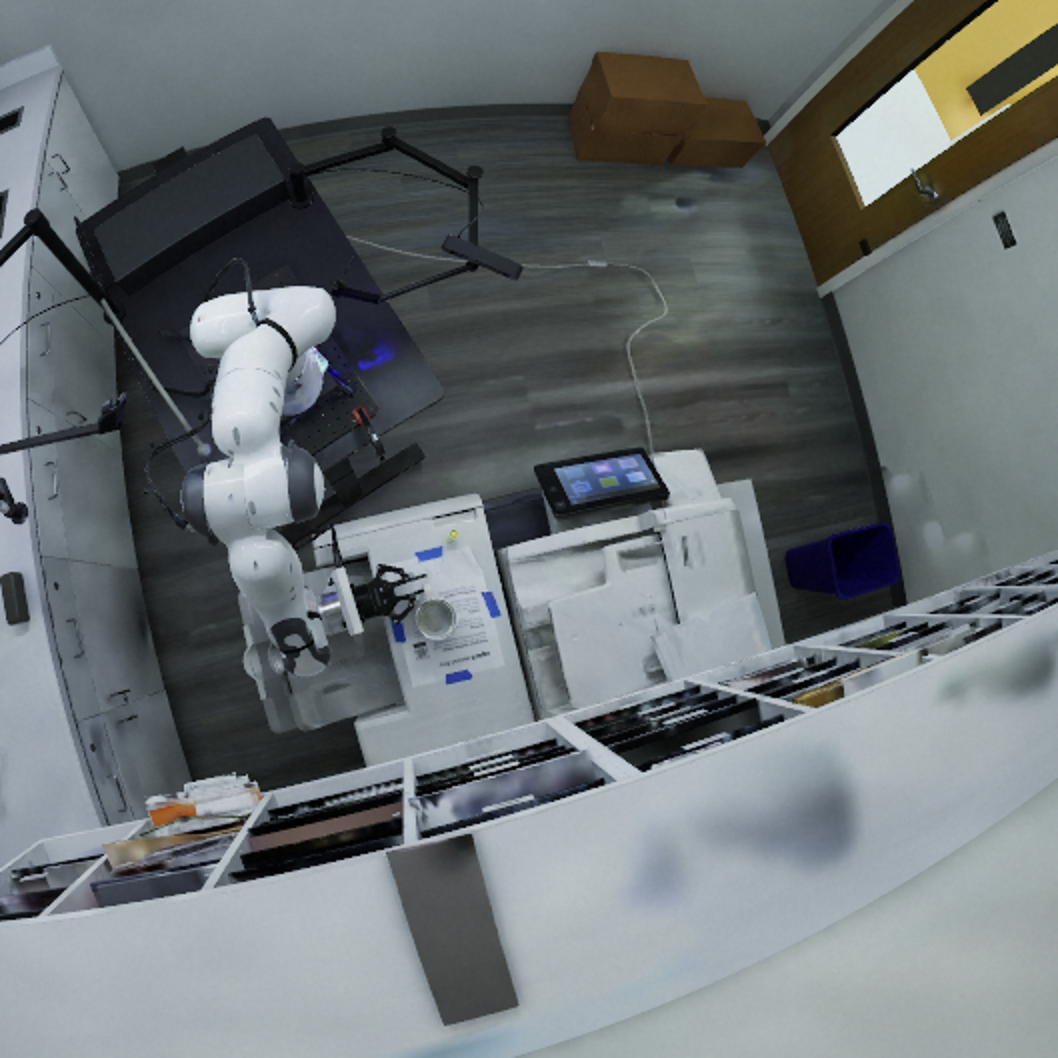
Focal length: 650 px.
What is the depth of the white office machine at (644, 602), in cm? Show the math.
Actual size ≈ 54.7 cm
Edge pixels: (522, 633), (753, 575)
Apparent size = sqrt((753 - 522)^2 + (633 - 575)^2) = 238 px
Depth = focal length * actual size / apparent size = 650 * 54.7 / 238 = 149.4 cm
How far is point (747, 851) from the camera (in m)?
0.740
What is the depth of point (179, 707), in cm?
208.6
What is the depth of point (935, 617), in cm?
113.8
